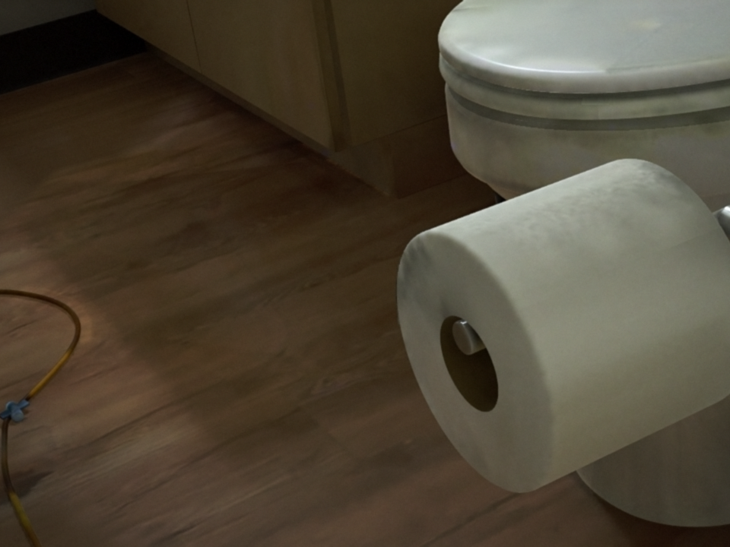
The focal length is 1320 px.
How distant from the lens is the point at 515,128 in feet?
3.20

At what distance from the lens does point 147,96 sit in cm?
239.8

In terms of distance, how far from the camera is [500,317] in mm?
518

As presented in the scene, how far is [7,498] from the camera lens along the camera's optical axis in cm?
136.5

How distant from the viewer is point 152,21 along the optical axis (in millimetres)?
2285

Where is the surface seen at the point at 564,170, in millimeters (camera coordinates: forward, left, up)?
(966, -147, 76)

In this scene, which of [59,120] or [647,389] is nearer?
[647,389]

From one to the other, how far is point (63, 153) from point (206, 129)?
23.9 cm

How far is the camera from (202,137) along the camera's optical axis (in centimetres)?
218.0

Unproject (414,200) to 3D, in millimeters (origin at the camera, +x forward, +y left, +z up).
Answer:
(1857, -70, 102)

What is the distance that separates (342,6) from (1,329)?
602 mm

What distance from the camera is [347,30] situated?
1.73 m

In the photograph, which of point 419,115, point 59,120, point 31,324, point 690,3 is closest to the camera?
point 690,3

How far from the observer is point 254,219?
6.150 feet

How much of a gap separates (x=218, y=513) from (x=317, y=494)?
0.10 meters

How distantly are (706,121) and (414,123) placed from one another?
3.039 ft

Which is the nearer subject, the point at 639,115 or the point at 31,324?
the point at 639,115

